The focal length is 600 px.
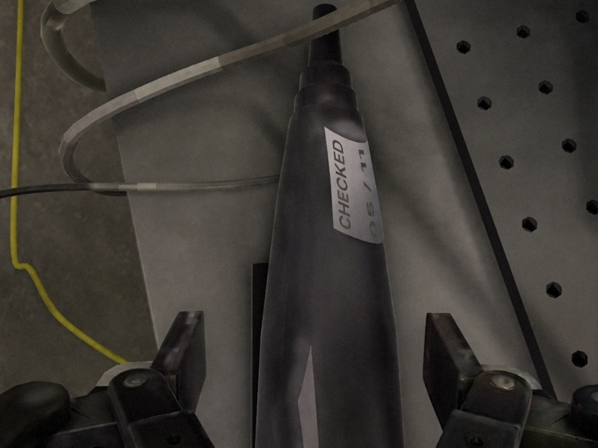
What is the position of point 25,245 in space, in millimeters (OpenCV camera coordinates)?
(-459, 37, 1004)

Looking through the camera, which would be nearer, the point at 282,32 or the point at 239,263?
the point at 239,263

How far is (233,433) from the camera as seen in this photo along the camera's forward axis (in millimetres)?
218

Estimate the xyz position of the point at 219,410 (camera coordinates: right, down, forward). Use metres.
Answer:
(-0.029, 0.069, 0.220)

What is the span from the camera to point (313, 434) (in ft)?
0.569

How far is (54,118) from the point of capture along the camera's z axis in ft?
3.473

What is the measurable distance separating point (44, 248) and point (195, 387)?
0.935m

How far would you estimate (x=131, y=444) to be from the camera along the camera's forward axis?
0.103 m

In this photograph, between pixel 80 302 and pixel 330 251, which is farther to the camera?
pixel 80 302

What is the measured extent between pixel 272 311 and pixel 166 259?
60mm

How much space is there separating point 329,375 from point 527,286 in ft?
0.283

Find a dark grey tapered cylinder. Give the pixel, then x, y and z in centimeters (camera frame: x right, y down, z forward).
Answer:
(348, 321), at (1.6, 3.0, 18.7)

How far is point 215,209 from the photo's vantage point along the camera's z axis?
238mm

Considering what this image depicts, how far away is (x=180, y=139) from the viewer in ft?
0.806

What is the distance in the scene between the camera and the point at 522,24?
243 mm

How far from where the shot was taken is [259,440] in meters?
0.188

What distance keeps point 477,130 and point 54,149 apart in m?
0.957

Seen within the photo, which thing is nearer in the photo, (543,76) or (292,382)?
(292,382)
